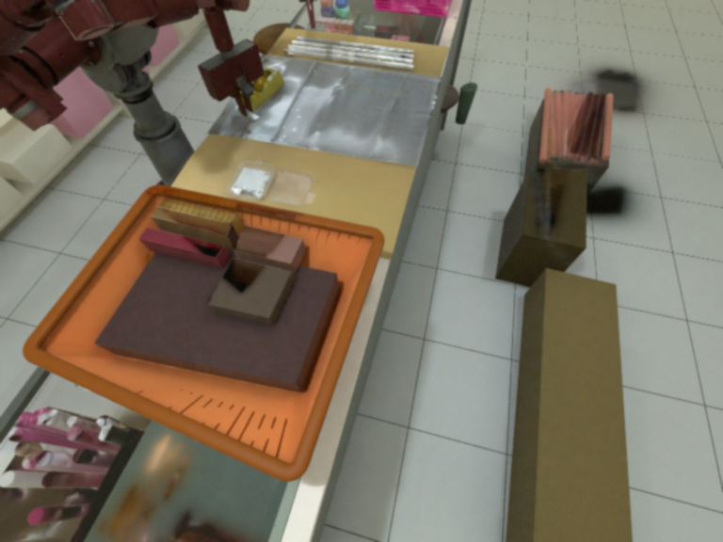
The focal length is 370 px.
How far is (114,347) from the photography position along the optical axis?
27.18 inches

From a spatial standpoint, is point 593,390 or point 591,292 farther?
point 591,292

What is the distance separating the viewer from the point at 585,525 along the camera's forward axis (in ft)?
3.574

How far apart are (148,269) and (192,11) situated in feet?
1.720

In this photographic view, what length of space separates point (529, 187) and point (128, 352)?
1.594 metres

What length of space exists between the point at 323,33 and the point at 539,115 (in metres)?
1.434

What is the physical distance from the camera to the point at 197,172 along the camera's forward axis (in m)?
1.024

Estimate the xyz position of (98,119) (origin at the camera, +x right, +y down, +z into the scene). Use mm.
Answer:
(-1654, -950, 2298)

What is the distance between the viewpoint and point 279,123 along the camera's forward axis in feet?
3.685

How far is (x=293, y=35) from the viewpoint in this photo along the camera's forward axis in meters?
1.391

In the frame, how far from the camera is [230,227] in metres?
0.759

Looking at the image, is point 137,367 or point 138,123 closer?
point 137,367

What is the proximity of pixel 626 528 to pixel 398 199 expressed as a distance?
1.183 m

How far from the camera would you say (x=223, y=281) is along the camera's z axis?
71.4cm

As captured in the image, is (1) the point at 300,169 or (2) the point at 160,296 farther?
(1) the point at 300,169

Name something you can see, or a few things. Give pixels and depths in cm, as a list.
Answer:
- large silver-grey plastic sheet (265, 126): 111.8 cm
- long silver-white tube (363, 62): 127.9 cm

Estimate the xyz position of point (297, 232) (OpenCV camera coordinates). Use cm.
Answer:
(-13.9, -8.2, 78.7)

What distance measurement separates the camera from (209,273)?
0.768m
